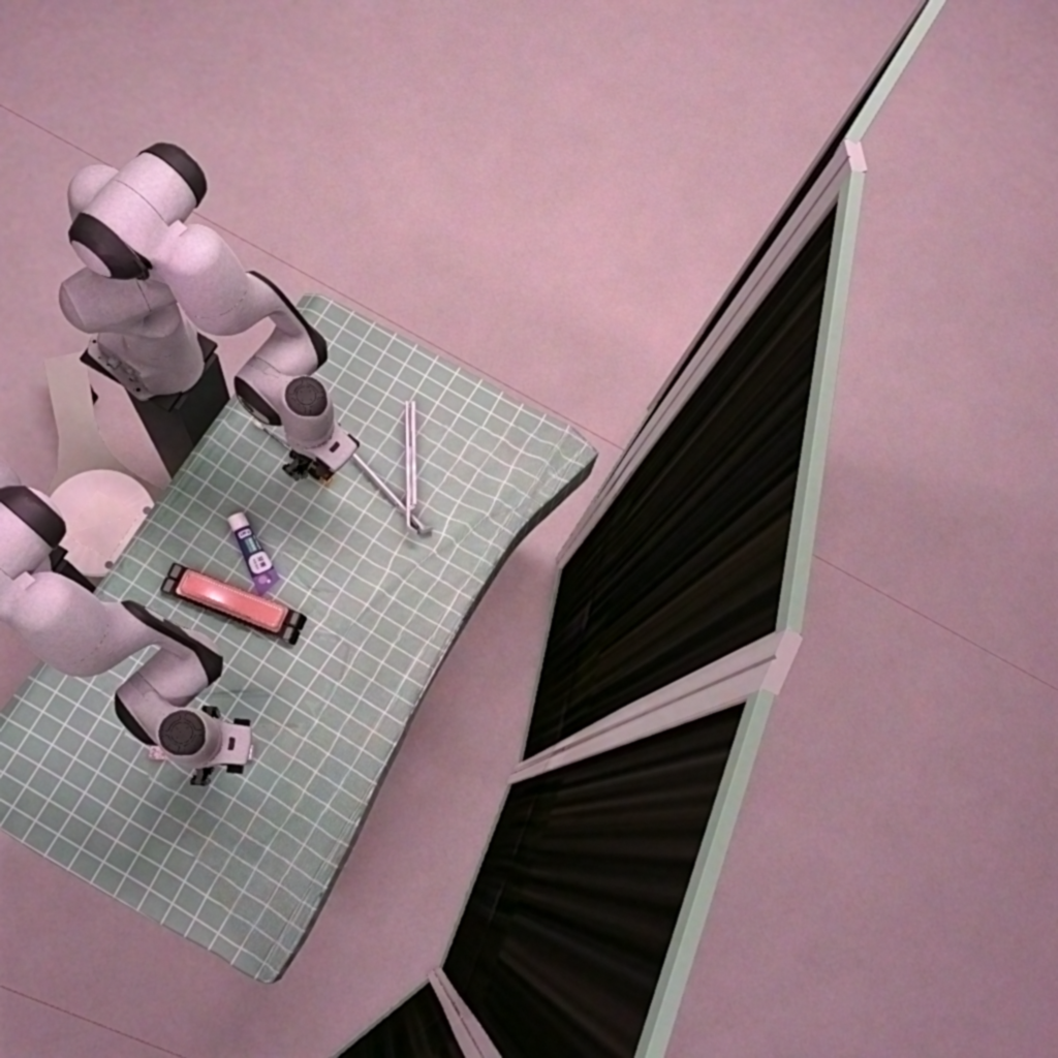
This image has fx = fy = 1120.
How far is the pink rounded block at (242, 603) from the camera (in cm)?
209.1
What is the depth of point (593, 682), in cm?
206.6
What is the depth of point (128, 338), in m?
2.002
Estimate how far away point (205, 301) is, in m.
1.636
